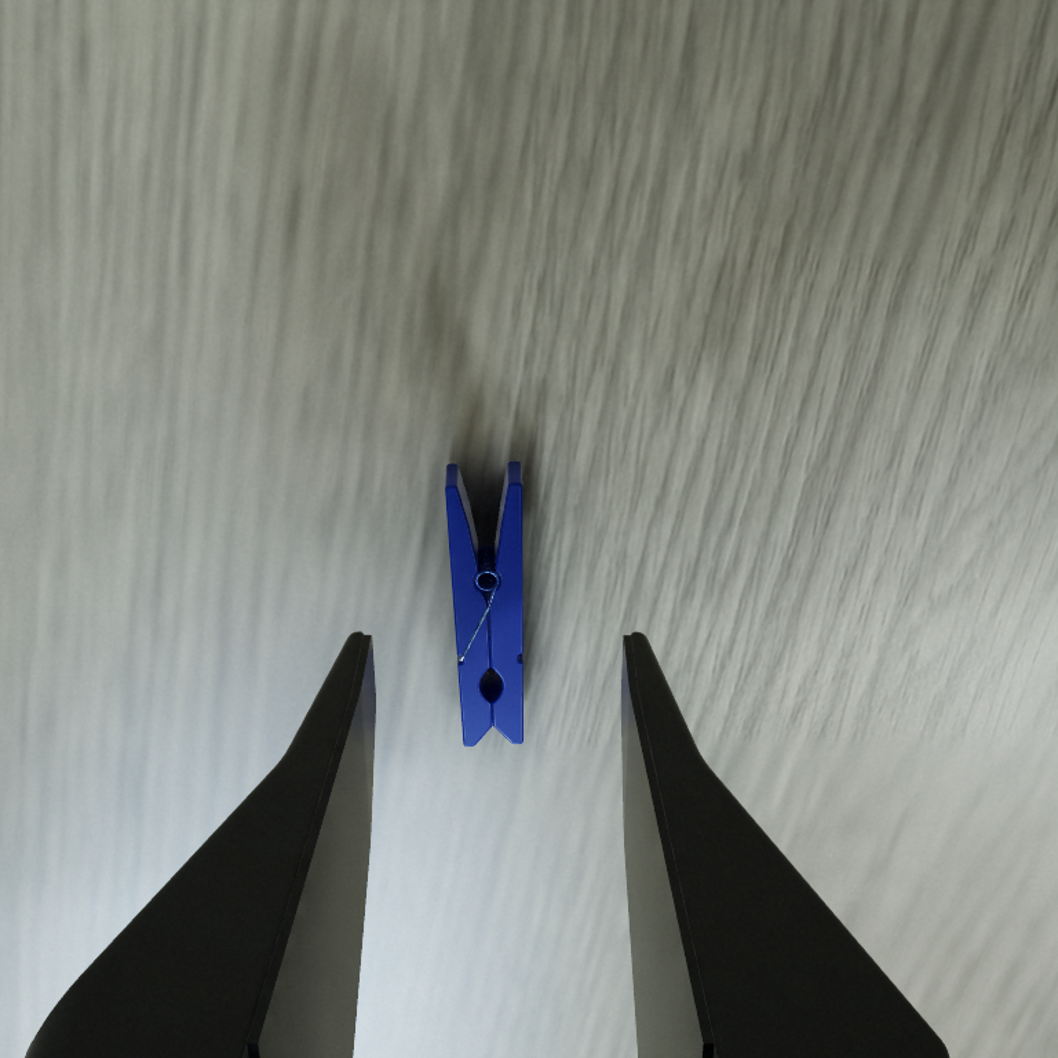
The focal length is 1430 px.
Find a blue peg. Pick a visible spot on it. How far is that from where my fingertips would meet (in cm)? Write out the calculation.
Where the fingertips would meet: at (498, 669), depth ≈ 19.3 cm
Blue peg: at (485, 641), depth ≈ 21.0 cm
Forward = object depth - fingertip depth = 21.0 - 19.3 = 1.7 cm
Right of the fingertips ≈ -0.2 cm
Down from the fingertips ≈ -0.2 cm
Straight-line distance = √(forward² + right² + down²) = √(1.7² + (-0.2)² + (-0.2)²) = 1.7 cm
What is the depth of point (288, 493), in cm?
20.8
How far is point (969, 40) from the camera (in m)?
0.181
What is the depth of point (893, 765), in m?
0.234
